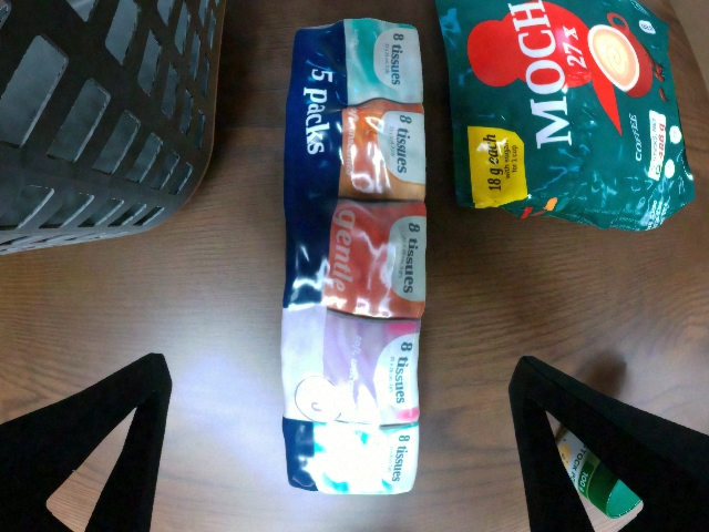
i need the depth for the green coffee bag @ x=581, y=119
15.5 cm
Checking: how far is pixel x=109, y=109 from my camera right now?
6.9 cm
How much distance separates the camera from pixel x=448, y=105?
21.4 cm
Next, the distance between the long multicoloured pack @ x=337, y=262 and the green coffee bag @ x=581, y=119.
16.6 cm
What's the range from the camera to the long multicoloured pack @ x=337, y=262?
15.0 cm
quick check: pixel x=672, y=469 or pixel x=450, y=470 closer to cam?
Pixel x=672, y=469
Distance of pixel x=16, y=304 from the lens?
18.9 cm
What distance separates pixel x=551, y=182 from the camera?
16.4 cm
